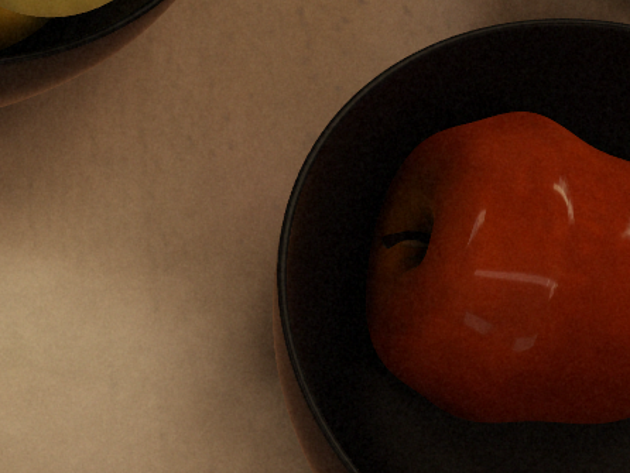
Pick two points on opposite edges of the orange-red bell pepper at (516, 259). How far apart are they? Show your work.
Physical span: about 7.6 cm
Opposite edges: (516, 111), (516, 422)
Span in the image = 422 - 111 = 311 px
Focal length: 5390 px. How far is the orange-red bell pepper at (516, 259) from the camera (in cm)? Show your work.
Depth = focal length * physical span / span in the image = 5390 * 7.6 / 311 = 131.7 cm
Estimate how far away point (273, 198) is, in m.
1.387
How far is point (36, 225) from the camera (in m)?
1.374
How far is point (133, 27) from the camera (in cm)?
133.9
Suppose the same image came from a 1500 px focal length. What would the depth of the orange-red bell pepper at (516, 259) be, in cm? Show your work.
Depth = focal length * physical span / span in the image = 1500 * 7.6 / 311 = 36.7 cm
